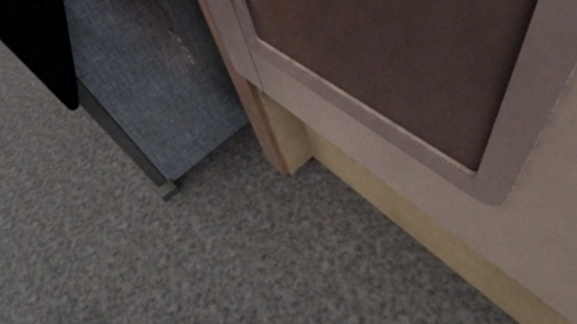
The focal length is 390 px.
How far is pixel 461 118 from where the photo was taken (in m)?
0.191

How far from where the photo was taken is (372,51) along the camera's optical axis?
20.6 cm

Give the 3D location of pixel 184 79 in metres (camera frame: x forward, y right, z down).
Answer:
(0.503, -0.143, -0.112)

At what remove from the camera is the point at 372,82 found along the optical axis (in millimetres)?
227

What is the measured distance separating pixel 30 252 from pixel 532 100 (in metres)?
0.685

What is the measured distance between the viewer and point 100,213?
605mm

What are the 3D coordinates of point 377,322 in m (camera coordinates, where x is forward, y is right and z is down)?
(0.454, 0.094, 0.175)

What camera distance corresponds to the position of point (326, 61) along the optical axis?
0.820 ft

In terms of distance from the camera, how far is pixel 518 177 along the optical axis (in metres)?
0.185

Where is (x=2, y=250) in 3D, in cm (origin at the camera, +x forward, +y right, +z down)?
(60.1, -46.9, 14.0)

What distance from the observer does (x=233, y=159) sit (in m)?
0.613

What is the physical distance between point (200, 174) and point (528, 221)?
481mm

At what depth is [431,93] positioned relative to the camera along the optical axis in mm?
194

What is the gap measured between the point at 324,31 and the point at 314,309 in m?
0.348

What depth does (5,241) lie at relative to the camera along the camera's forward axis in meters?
0.610
